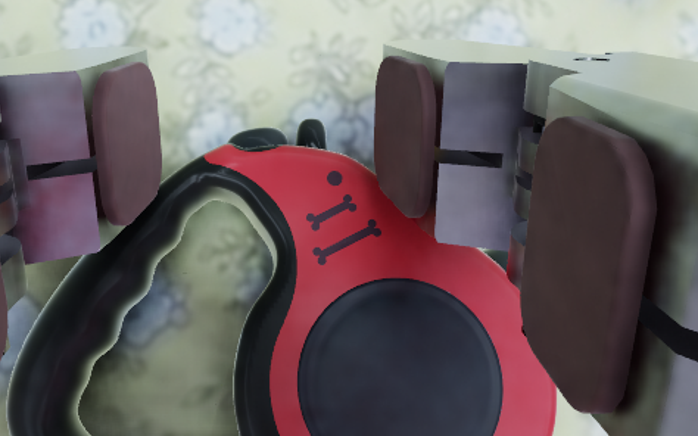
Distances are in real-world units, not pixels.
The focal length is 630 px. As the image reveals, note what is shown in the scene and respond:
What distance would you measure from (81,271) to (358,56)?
0.100m

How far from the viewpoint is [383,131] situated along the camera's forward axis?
0.449 ft

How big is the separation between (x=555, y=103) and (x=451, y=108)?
34 mm

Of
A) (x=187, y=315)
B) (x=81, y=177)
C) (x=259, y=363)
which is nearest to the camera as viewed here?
(x=81, y=177)

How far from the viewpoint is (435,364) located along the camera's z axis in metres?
0.147

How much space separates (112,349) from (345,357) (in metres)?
0.064

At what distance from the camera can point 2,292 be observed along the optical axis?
2.94 inches

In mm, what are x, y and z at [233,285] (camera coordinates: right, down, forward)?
(-32, 19, 173)

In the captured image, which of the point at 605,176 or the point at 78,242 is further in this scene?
the point at 78,242

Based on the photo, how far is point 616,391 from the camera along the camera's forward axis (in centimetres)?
6.5

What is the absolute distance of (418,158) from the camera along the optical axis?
0.383 ft

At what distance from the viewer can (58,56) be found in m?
0.121

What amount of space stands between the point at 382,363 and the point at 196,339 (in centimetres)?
5.4

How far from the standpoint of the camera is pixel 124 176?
116 millimetres

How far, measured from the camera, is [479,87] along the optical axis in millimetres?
108

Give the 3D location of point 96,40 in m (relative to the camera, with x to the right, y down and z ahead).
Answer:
(-0.070, -0.049, 0.168)

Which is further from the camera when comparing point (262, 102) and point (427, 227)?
point (262, 102)

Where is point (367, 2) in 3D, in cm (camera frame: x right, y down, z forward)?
(0.5, -6.5, 19.0)

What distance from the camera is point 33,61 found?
0.374ft

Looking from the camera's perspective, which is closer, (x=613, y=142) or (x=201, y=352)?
(x=613, y=142)

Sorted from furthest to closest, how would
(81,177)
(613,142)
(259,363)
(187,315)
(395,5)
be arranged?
(395,5) > (187,315) > (259,363) > (81,177) > (613,142)

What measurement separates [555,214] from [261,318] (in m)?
0.087
